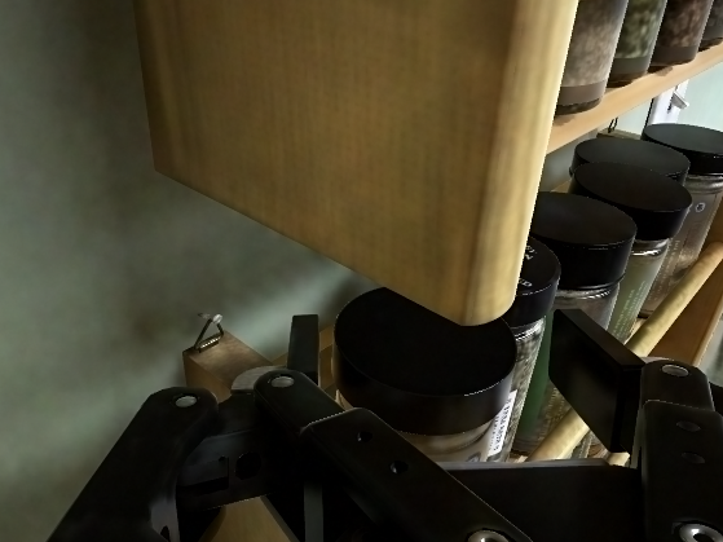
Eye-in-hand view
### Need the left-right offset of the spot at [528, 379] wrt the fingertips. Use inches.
1.6 inches to the right

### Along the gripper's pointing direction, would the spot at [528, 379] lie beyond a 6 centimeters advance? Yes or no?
no

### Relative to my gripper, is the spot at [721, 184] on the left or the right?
right

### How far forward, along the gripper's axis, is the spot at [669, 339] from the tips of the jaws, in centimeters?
about 19.4 centimeters

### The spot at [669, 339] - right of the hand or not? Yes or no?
yes

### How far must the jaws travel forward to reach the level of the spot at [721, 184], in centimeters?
about 14.3 centimeters

